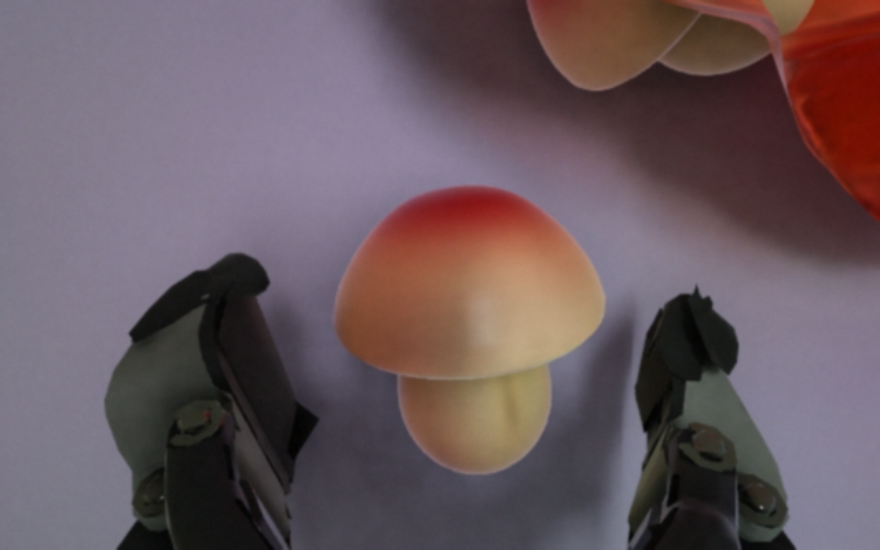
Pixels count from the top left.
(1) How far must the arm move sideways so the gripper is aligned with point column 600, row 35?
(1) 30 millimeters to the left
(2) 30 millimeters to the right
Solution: (2)
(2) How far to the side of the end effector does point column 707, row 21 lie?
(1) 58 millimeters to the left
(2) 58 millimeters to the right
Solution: (2)
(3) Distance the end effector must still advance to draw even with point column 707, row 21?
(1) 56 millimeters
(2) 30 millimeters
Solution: (2)
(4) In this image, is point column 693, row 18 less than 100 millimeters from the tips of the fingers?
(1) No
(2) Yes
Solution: (2)
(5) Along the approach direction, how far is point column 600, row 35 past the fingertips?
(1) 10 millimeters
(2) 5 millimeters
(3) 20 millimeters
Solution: (3)
